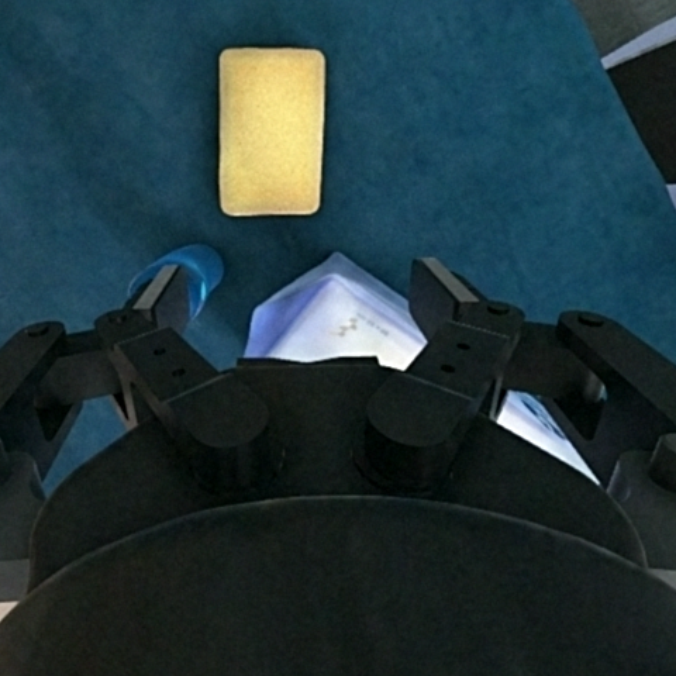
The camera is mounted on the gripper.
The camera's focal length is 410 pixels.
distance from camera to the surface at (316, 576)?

2.6 cm

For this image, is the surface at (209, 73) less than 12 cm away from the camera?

no

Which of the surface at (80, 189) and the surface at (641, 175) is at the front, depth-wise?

the surface at (80, 189)

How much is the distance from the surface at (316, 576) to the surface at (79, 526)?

4.5 cm

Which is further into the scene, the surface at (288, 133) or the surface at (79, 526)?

the surface at (288, 133)

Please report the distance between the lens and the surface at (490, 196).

31.5 cm

